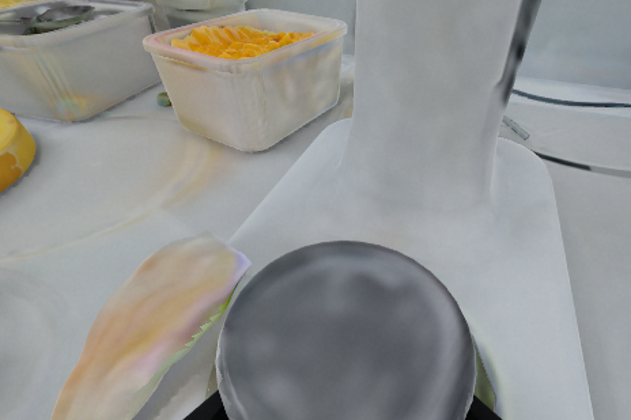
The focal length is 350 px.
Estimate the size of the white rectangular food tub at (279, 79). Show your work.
Physical span ~ 21.6 cm
Edge pixels: (170, 100), (342, 59)
Span in pixels = sqrt((342 - 170)**2 + (100 - 59)**2) = 177 px
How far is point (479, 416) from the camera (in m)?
0.078
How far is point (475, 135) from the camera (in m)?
0.209
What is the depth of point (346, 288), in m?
0.092
